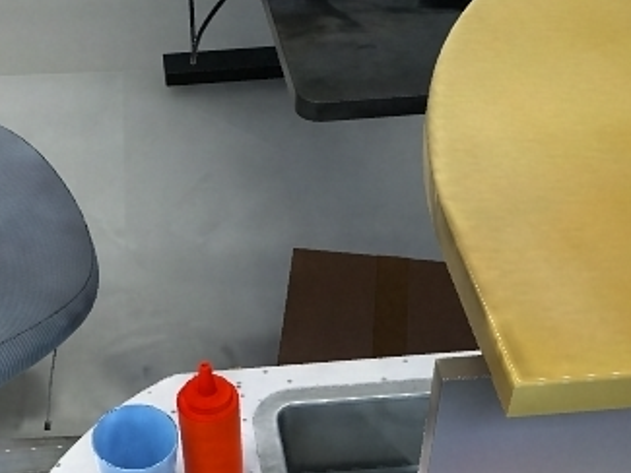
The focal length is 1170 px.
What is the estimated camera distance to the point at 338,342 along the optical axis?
4.528ft

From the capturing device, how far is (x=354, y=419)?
2.506 ft

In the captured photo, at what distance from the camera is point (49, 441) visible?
1.26 metres

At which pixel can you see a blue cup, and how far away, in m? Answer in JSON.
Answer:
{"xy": [123, 460], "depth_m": 0.677}

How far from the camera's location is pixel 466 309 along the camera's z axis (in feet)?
0.74

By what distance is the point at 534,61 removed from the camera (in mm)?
280

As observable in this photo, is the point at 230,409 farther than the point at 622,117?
Yes

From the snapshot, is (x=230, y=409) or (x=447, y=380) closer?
(x=447, y=380)

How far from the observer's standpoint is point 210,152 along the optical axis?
1.89 meters

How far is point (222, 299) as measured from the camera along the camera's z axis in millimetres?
1631

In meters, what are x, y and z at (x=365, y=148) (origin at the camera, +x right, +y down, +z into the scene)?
(0.079, -0.142, 1.922)

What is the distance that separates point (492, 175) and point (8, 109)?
71.35 inches

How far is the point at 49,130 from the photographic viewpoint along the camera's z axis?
1.92m

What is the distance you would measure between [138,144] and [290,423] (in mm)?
1207

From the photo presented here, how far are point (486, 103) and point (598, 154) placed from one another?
0.090ft

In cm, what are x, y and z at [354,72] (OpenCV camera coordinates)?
(2.5, -10.9, 79.7)

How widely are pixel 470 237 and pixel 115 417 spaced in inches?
18.07
